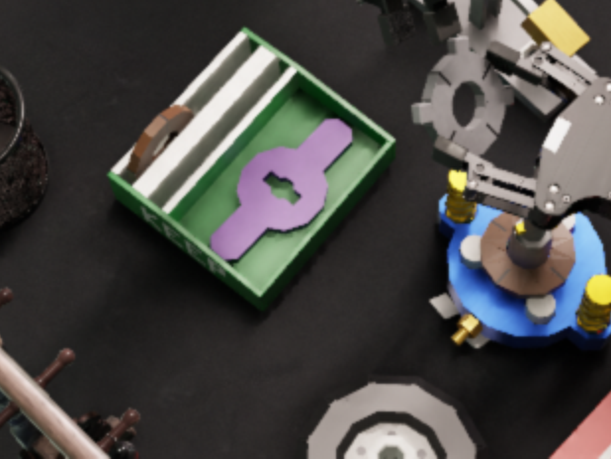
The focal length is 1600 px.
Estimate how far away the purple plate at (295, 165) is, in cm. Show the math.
True span ≈ 6.0 cm
Edges: (262, 152), (301, 229)
Apparent span = √((301 − 262)² + (229 − 152)²) = 86 px
Distance from the camera = focal length × true span ÷ apparent span = 1600 × 6.0 ÷ 86 = 111.6 cm
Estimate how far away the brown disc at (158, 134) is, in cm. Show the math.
True span ≈ 5.6 cm
Edges: (126, 170), (184, 107)
Apparent span = √((184 − 126)² + (170 − 107)²) = 86 px
Distance from the camera = focal length × true span ÷ apparent span = 1600 × 5.6 ÷ 86 = 104.2 cm
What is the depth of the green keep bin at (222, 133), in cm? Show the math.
True span ≈ 14.5 cm
Edges: (180, 249), (323, 83)
Apparent span = √((323 − 180)² + (249 − 83)²) = 219 px
Distance from the camera = focal length × true span ÷ apparent span = 1600 × 14.5 ÷ 219 = 105.9 cm
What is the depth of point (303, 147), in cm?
106.6
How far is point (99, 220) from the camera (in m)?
1.08
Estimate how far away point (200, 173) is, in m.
1.04
